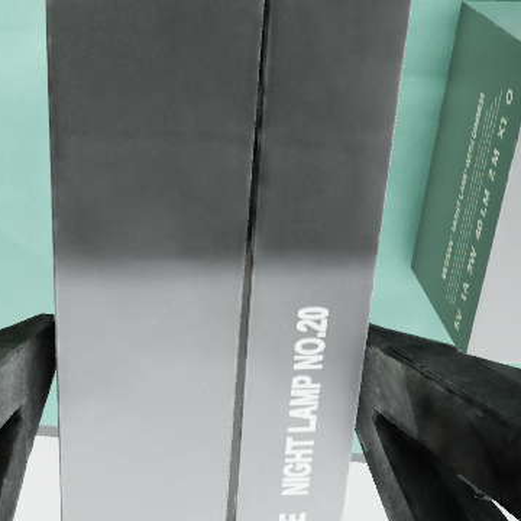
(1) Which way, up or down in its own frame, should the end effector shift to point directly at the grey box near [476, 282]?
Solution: down
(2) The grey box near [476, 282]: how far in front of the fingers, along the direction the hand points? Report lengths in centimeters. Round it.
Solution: 19 cm
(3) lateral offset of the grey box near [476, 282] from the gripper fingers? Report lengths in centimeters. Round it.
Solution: right by 14 cm
